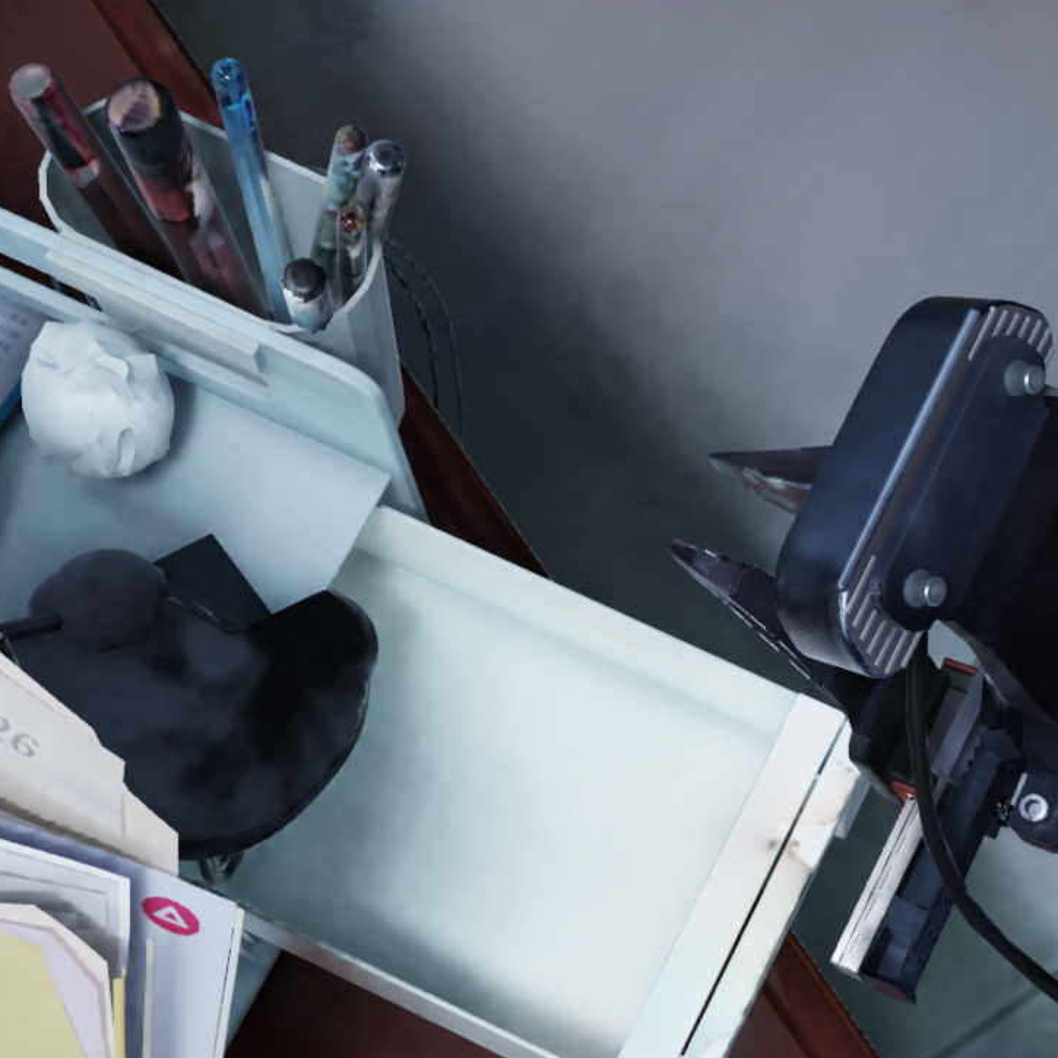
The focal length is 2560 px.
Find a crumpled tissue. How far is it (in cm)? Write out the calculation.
Location: (117, 406)
Endpoints: (97, 320), (97, 477)
Apparent size = 477 - 320 = 157 px
Physical size ≈ 3.9 cm
Distance from the camera = focal length * physical size / apparent size = 2560 * 3.9 / 157 = 63.6 cm
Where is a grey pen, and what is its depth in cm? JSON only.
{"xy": [310, 310], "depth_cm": 60.5}
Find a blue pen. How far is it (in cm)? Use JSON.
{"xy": [240, 98], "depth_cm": 60.4}
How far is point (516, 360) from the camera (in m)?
1.658
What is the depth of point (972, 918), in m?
0.534
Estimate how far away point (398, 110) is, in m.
1.722
